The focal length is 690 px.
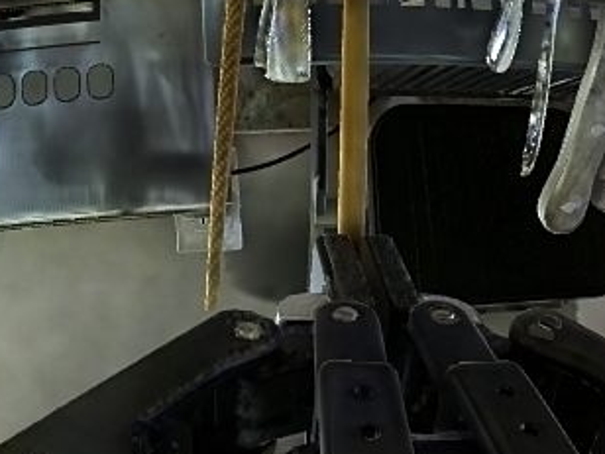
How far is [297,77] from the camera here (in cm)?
24.7

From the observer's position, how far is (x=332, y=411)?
0.296 feet

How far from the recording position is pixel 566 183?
27.9 cm

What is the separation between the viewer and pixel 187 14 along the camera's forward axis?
492mm

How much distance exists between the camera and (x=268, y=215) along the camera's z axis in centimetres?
76.7

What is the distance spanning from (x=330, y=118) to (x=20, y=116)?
377 mm

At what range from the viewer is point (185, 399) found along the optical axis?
0.10 metres

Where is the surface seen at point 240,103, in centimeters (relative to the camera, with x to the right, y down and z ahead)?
(-6.7, -13.6, 74.0)

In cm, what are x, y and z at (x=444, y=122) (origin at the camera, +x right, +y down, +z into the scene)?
(13.5, -10.1, 64.3)

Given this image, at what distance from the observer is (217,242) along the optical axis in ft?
0.53

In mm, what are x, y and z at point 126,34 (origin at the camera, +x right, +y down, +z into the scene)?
(-127, -144, 482)

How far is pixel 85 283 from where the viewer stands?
2.383ft

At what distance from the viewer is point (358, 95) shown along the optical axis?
169mm

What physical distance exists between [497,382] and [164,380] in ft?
0.17
